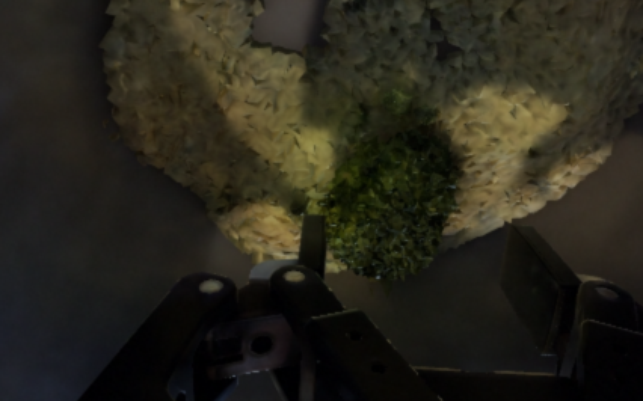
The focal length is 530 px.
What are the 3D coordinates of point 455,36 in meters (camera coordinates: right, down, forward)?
(0.042, -0.051, 0.167)

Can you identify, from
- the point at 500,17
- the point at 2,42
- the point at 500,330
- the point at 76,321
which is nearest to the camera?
the point at 2,42

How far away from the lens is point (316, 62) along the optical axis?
0.172 m

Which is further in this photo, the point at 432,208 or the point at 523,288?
the point at 432,208

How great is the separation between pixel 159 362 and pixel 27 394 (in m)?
0.045

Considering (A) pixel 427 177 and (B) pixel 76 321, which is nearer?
(B) pixel 76 321

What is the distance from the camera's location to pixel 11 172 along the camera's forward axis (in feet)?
0.402

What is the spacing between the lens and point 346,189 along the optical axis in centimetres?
18.0

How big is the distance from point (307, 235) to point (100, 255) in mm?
60

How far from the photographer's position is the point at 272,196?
195mm

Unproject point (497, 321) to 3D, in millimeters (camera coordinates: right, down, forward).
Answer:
(63, 44, 192)

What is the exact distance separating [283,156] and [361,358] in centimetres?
10.7

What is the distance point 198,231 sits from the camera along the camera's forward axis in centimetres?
19.6

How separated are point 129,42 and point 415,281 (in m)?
0.137

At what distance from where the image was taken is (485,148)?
0.184 m

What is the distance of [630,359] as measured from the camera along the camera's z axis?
3.71 inches

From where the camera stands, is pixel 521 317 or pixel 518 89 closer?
pixel 521 317

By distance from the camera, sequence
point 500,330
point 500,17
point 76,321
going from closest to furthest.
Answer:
point 76,321 → point 500,17 → point 500,330

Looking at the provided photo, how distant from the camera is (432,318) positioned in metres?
0.202

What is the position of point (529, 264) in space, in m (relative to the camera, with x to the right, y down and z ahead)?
(0.058, 0.018, 0.150)

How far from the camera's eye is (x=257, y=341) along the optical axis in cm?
12.4

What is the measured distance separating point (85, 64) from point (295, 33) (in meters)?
0.064

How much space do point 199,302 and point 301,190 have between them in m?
0.088
